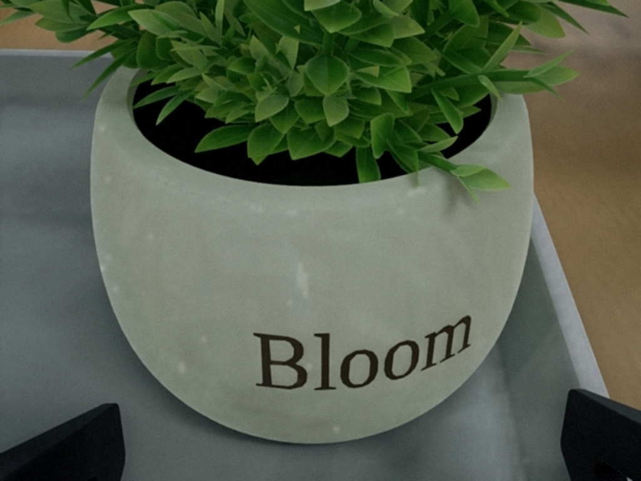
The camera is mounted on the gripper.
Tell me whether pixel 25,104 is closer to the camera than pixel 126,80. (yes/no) No
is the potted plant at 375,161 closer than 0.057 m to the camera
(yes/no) No
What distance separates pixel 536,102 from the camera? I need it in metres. 0.316 m
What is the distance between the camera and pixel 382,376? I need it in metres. 0.132 m
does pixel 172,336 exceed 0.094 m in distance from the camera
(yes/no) Yes
